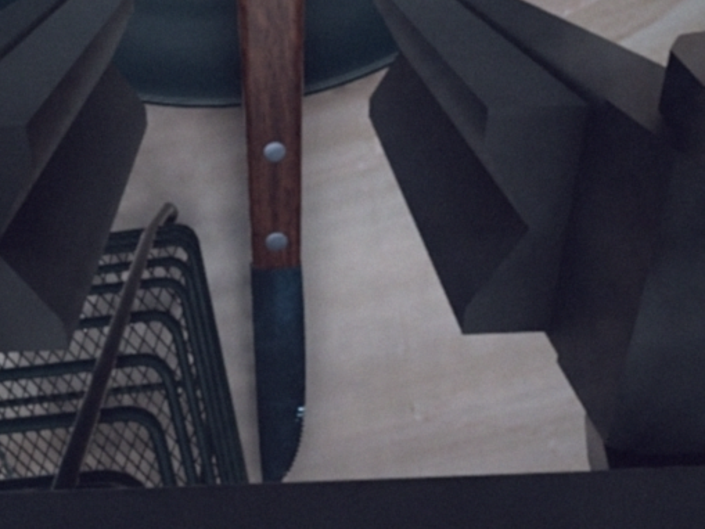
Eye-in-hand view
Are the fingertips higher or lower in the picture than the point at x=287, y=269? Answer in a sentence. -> In the picture, the fingertips appear higher than the point at x=287, y=269.
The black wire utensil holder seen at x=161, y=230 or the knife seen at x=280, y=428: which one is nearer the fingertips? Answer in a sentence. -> The black wire utensil holder — that one's closer.
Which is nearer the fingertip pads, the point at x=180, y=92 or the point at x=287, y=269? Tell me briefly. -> Nearer: the point at x=180, y=92
